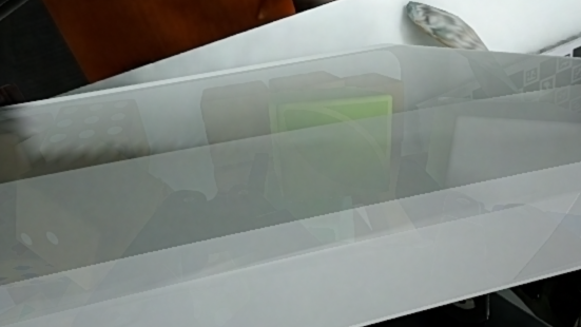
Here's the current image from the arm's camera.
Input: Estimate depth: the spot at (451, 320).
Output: It's roughly 72 millimetres from the lens.
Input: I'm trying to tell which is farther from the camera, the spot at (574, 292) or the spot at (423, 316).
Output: The spot at (574, 292) is the more distant one.
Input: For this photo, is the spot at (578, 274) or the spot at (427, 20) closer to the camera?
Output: Pretty sure it's the spot at (578, 274).
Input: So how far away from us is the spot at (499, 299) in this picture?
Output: It's about 84 millimetres away.
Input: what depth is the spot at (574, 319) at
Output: I'd estimate 102 millimetres.
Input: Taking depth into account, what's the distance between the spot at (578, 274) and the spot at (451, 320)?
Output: My estimate is 53 millimetres.
